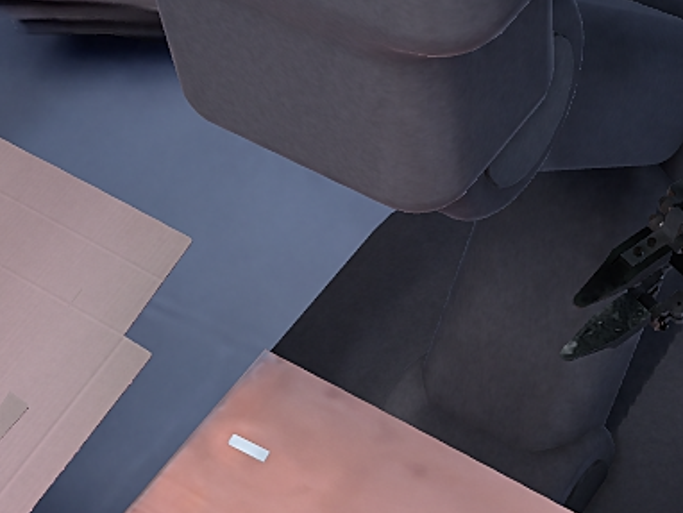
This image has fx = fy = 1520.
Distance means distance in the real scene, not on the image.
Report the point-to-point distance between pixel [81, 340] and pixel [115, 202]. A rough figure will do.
Looks like 11 cm.
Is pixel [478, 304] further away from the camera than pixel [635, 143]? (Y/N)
Y
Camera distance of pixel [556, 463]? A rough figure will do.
134 cm from the camera.
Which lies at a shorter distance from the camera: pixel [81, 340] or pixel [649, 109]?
The nearer one is pixel [81, 340].
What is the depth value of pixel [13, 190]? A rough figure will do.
Maybe 106 cm.
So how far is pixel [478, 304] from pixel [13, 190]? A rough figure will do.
Close to 48 cm.
